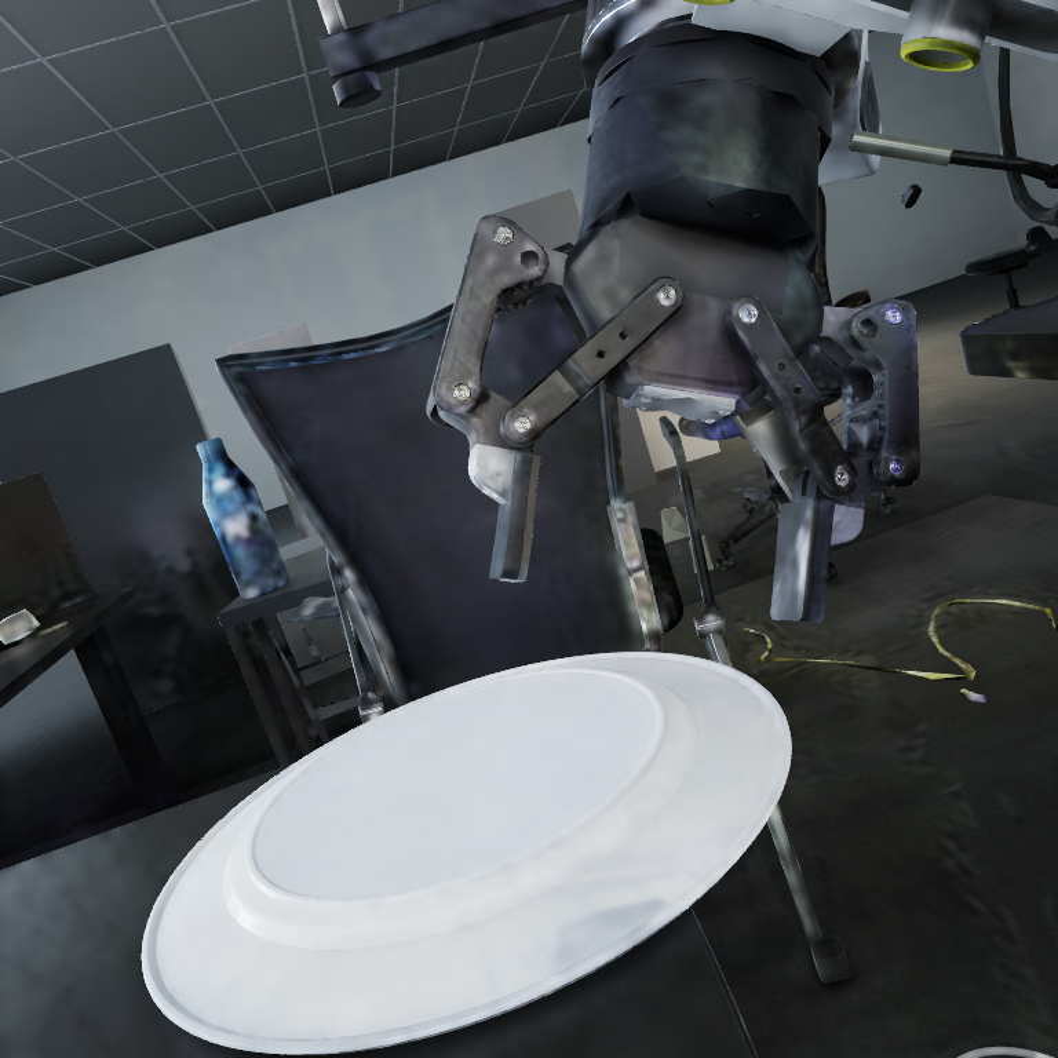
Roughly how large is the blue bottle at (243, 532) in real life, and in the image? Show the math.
Actual size ~ 37.8 cm
Edges: (207, 441), (268, 593)
Size in the image = sqrt((268 - 207)**2 + (593 - 441)**2) = 164 px
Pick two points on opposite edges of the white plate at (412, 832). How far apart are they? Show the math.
Actual size ~ 17.8 cm
Edges: (149, 990), (785, 717)
Size in the image = sqrt((785 - 149)**2 + (990 - 717)**2) = 692 px
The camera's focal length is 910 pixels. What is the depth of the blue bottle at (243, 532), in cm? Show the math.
Distance = focal length * actual size / size in the image = 910 * 37.8 / 164 = 209.7 cm
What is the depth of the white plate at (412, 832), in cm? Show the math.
Distance = focal length * actual size / size in the image = 910 * 17.8 / 692 = 23.4 cm
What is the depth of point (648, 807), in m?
0.221
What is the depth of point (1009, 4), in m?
0.213
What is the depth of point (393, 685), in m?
1.171
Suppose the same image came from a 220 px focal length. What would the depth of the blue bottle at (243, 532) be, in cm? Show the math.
Distance = focal length * actual size / size in the image = 220 * 37.8 / 164 = 50.7 cm
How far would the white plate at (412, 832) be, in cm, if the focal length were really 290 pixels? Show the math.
Distance = focal length * actual size / size in the image = 290 * 17.8 / 692 = 7.5 cm
